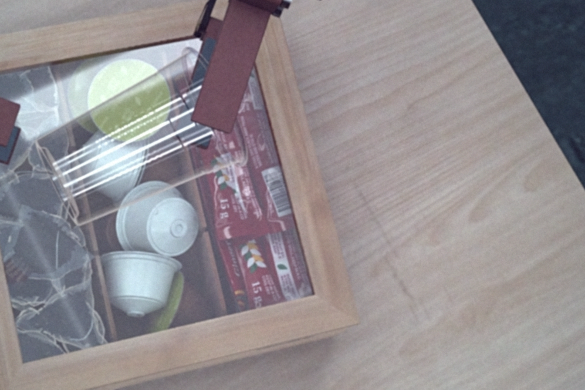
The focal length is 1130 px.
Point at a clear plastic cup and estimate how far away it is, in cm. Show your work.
Location: (101, 157)
Edge pixels: (114, 95), (166, 190)
Size in the image = sqrt((166 - 114)**2 + (190 - 95)**2) = 108 px
Actual size ~ 5.5 cm
Depth = focal length * actual size / size in the image = 1130 * 5.5 / 108 = 57.5 cm
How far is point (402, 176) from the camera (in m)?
0.822
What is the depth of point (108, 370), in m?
0.675
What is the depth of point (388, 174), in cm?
82.0
